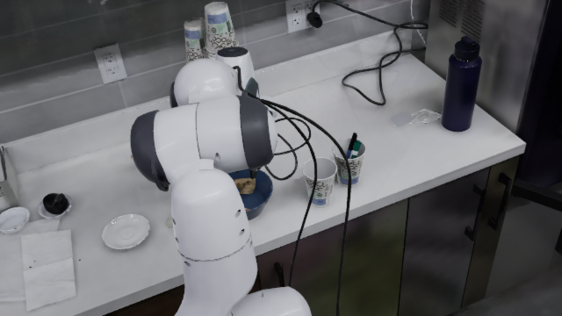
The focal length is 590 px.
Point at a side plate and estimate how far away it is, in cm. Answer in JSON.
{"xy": [118, 235], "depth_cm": 152.8}
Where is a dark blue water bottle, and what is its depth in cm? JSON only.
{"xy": [455, 95], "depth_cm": 169.0}
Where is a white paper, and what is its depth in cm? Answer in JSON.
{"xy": [54, 281], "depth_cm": 142.6}
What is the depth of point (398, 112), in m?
1.865
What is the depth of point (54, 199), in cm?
159.3
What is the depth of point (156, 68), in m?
1.772
